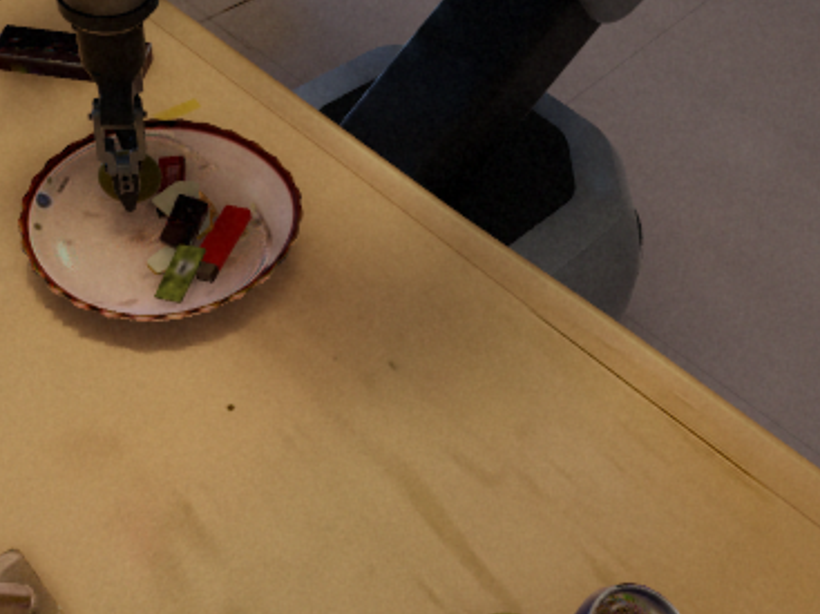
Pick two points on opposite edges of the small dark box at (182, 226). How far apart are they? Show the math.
True size ≈ 4.6 cm
Endpoints: (173, 247), (195, 198)
Apparent size = √((195 − 173)² + (247 − 198)²) = 54 px
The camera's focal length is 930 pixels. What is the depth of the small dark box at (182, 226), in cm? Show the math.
Depth = focal length × true size / apparent size = 930 × 4.6 / 54 = 79.2 cm
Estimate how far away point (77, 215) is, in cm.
80.6
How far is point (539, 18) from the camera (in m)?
1.022
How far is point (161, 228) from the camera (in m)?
0.811
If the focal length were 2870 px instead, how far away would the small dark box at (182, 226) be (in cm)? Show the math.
Depth = focal length × true size / apparent size = 2870 × 4.6 / 54 = 244.5 cm
